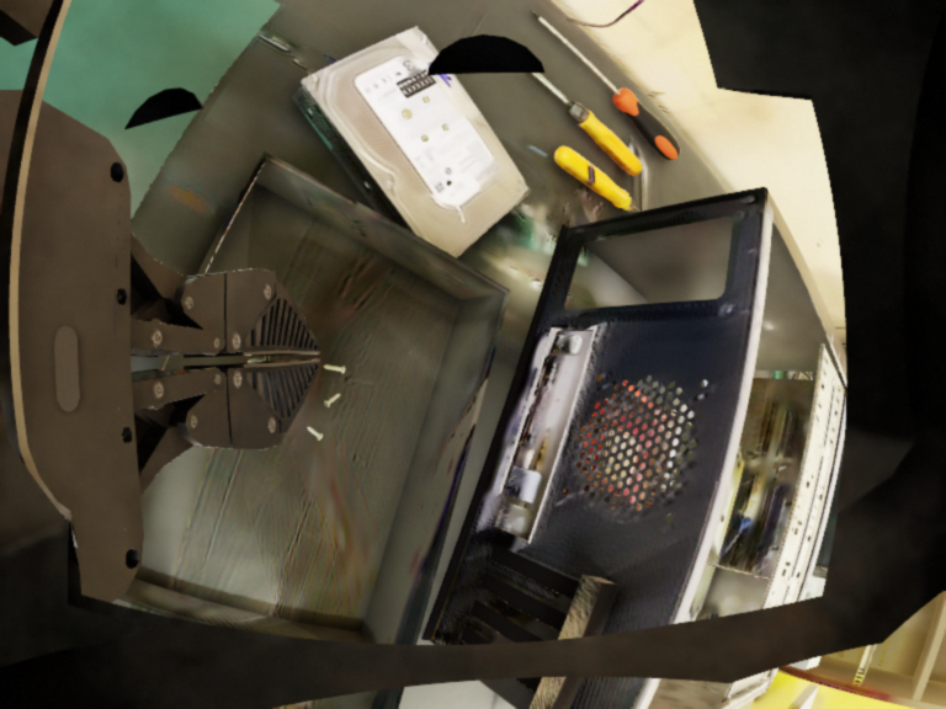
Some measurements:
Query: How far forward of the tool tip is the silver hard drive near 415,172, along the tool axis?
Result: The silver hard drive near 415,172: 7.2 cm.
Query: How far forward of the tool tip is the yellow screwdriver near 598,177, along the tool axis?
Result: The yellow screwdriver near 598,177: 19.0 cm.
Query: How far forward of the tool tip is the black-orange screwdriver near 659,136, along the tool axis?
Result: The black-orange screwdriver near 659,136: 25.0 cm.
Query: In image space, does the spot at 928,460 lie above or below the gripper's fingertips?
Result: The spot at 928,460 appears below the gripper's fingertips in the shot.
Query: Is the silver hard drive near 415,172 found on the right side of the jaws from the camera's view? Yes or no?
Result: yes
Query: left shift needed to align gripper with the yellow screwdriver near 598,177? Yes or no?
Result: no
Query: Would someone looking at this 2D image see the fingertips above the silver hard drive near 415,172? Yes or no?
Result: No.
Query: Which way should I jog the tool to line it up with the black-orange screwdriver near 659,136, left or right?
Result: right
